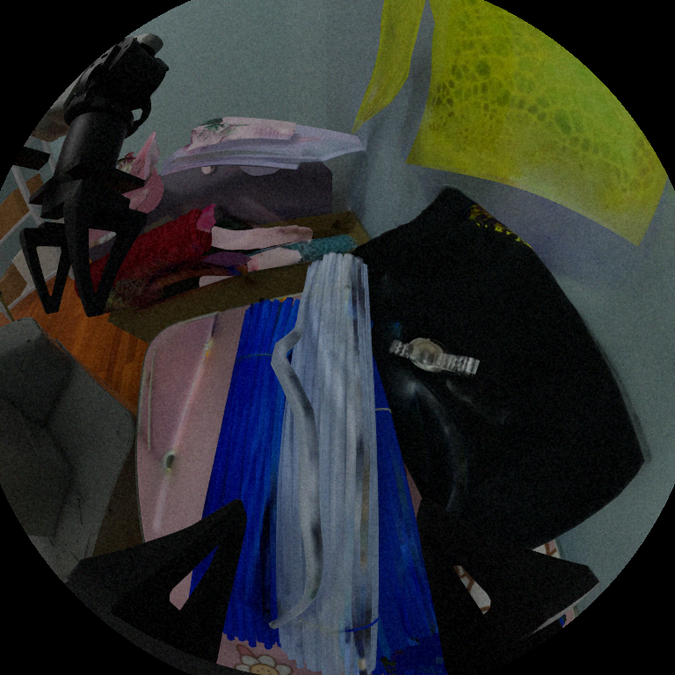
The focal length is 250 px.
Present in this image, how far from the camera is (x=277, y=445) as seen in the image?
0.536 ft

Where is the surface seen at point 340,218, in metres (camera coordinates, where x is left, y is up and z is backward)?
(-0.008, 0.307, -0.606)

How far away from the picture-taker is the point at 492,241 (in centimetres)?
17.2

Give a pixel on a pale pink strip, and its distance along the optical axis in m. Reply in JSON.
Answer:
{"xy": [232, 237], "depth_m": 0.458}

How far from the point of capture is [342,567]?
9.1cm

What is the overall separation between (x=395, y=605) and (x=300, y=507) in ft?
0.417

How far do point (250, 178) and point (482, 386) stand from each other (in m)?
0.607

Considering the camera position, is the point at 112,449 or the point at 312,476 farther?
the point at 112,449

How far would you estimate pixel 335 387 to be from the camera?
0.480ft

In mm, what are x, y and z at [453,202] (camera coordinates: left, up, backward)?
(-122, 141, -220)

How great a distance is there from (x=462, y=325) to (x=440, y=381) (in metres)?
0.048

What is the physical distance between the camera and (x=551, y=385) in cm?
13.1

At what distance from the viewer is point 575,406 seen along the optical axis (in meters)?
0.116

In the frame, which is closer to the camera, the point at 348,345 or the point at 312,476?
the point at 312,476

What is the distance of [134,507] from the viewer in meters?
0.254

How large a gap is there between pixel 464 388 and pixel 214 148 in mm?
557

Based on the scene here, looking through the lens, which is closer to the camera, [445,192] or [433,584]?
[433,584]

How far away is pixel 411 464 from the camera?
0.567 ft
